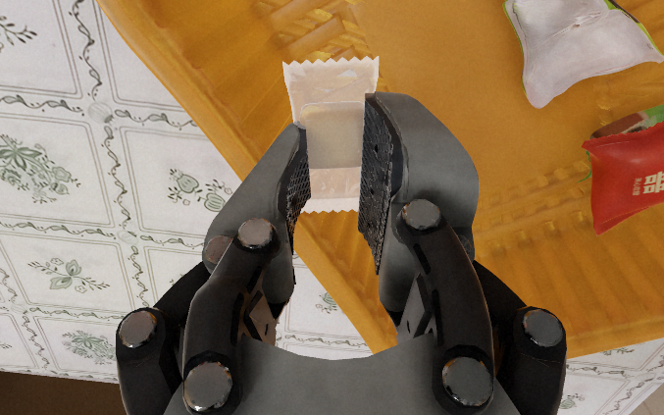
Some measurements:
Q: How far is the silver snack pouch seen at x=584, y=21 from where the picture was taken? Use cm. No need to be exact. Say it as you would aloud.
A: Sixteen centimetres
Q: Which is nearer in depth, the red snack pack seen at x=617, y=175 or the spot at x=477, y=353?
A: The spot at x=477, y=353
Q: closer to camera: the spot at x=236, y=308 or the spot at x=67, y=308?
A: The spot at x=236, y=308
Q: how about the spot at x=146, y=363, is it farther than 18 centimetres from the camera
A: No
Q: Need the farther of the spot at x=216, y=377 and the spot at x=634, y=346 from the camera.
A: The spot at x=634, y=346
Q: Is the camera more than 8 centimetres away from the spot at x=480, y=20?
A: Yes
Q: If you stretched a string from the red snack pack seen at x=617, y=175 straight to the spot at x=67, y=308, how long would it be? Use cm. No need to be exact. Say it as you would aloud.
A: Thirty-seven centimetres
